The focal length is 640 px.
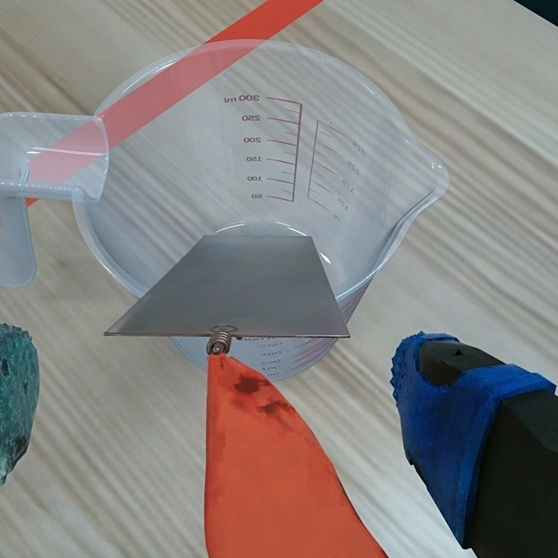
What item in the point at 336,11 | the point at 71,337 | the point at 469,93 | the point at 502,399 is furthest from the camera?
the point at 336,11

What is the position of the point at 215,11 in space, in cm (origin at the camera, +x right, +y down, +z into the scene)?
(-3.2, -13.6, 32.6)

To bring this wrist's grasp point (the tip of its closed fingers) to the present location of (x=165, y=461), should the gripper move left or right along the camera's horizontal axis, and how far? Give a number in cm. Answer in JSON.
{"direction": "left", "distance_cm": 2.9}

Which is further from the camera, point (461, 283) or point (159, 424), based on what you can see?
point (461, 283)

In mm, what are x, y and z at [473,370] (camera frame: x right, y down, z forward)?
(28, 13, 92)

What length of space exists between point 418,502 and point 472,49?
21.7 centimetres

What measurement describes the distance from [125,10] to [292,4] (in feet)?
0.281

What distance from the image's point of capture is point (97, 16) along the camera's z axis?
0.324m

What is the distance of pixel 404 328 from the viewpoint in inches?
9.75

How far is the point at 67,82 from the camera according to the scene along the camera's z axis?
0.999ft

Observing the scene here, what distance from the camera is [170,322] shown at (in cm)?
12.2

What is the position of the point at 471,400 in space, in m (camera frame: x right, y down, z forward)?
(0.027, 0.017, 0.091)

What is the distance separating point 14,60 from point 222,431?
286mm

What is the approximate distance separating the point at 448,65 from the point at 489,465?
259 millimetres

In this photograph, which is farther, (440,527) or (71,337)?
(71,337)

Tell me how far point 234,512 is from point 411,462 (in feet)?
0.166

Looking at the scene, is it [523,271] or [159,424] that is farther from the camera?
[523,271]

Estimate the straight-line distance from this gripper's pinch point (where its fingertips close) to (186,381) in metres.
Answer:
0.121

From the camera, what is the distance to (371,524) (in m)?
0.215

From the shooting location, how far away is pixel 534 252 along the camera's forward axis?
263 mm

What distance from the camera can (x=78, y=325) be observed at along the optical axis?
248 mm

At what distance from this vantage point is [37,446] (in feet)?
0.746

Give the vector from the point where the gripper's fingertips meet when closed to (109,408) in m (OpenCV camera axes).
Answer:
(-0.051, 0.037, 0.111)

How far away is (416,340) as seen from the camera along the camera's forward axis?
106 mm

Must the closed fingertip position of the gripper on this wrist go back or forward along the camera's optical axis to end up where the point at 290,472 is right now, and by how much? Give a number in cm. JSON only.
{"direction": "back", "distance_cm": 4.4}

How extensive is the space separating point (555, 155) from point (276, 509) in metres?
0.259

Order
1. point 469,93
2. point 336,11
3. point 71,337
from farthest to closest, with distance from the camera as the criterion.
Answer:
point 336,11 > point 469,93 > point 71,337
